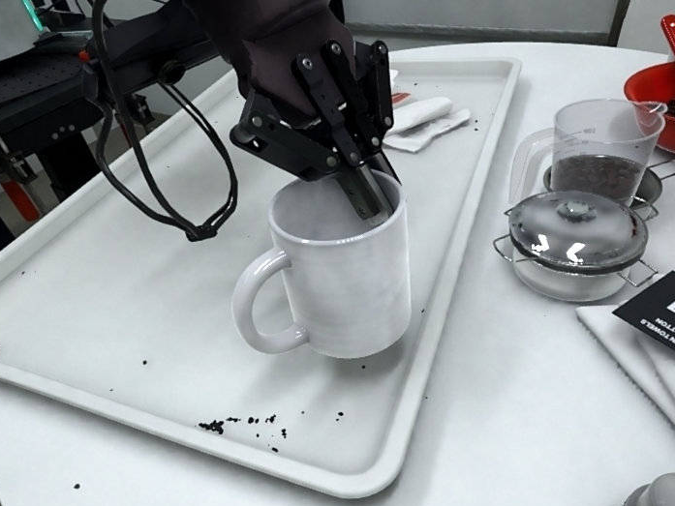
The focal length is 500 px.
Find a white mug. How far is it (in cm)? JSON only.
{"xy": [342, 251], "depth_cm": 26.7}
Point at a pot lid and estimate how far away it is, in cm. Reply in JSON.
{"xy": [541, 222], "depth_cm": 38.6}
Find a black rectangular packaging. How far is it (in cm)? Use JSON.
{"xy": [658, 310], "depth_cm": 32.2}
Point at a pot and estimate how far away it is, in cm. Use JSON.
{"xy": [618, 261], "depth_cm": 35.6}
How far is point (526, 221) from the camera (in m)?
0.40
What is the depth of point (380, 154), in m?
0.31
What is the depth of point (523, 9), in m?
1.27
